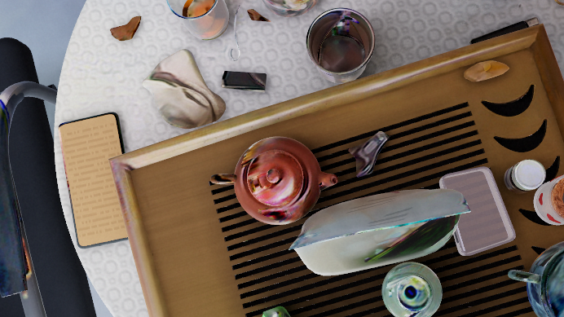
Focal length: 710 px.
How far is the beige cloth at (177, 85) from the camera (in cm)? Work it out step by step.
Real span ≈ 9.3 cm
Edges: (161, 61), (204, 125)
Span in pixels = sqrt((204 - 161)^2 + (125 - 61)^2) = 77 px
Depth = focal length * real span / span in pixels = 710 * 9.3 / 77 = 85.8 cm
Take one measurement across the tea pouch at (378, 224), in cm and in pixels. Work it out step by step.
Real span ≈ 6.4 cm
Edges: (372, 195), (387, 264)
Span in pixels = sqrt((387 - 372)^2 + (264 - 195)^2) = 71 px
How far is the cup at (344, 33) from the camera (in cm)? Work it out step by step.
Real span ≈ 8.0 cm
Edges: (323, 76), (356, 10)
Span in pixels = sqrt((356 - 323)^2 + (76 - 10)^2) = 74 px
Depth = focal length * real span / span in pixels = 710 * 8.0 / 74 = 76.8 cm
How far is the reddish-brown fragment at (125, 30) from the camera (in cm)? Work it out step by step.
Real span ≈ 3.4 cm
Edges: (113, 37), (139, 24)
Span in pixels = sqrt((139 - 113)^2 + (37 - 24)^2) = 29 px
Depth = focal length * real span / span in pixels = 710 * 3.4 / 29 = 83.2 cm
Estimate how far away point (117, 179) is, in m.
0.743
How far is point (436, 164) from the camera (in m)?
0.739
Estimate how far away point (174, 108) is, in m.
0.809
